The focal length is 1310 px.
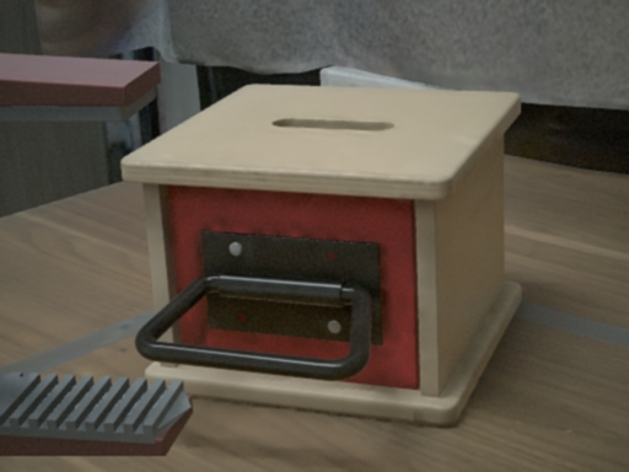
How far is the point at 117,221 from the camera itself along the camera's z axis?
0.851 meters

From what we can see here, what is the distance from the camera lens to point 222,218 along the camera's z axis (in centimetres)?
57.9

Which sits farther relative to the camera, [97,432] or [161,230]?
[161,230]

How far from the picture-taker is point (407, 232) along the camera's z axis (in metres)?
0.551

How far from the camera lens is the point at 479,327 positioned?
24.97 inches

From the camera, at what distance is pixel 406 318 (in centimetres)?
56.4

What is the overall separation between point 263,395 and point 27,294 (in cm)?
20.7

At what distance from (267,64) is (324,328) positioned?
0.520m

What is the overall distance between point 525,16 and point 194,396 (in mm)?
403

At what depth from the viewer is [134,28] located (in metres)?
1.235

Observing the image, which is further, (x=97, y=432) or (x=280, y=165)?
(x=280, y=165)

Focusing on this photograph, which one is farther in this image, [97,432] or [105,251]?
[105,251]

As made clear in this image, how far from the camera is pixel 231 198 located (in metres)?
0.574

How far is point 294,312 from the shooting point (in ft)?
1.905

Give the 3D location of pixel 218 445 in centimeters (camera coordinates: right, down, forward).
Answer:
(-4.1, 8.9, 55.8)

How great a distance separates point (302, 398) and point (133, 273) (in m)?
0.211

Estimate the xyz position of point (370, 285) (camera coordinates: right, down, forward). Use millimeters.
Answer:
(24, 21, 563)

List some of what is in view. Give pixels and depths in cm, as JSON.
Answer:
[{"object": "wooden drawer box", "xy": [291, 150], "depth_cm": 57.5}]
